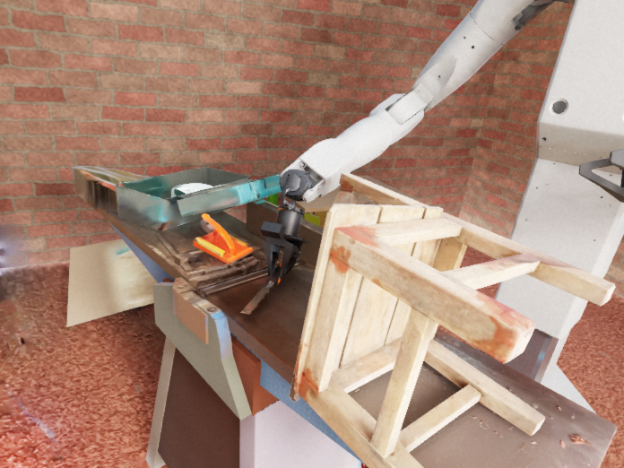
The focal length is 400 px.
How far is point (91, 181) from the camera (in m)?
1.26
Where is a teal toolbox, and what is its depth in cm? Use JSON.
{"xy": [156, 204], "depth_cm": 112.0}
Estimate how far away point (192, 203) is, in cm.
104.2
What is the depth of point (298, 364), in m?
0.59
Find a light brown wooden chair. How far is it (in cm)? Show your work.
Pixel: (363, 334)
Opposite edges: (306, 313), (545, 417)
Size in the image = √((545 - 306)² + (417 - 313)²) = 261 px
True size ≈ 39.5 cm
Distance from the camera = focal length · true size / size in the image = 400 · 39.5 / 261 = 60.5 cm
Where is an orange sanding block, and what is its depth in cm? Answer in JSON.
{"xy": [218, 240], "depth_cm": 104.3}
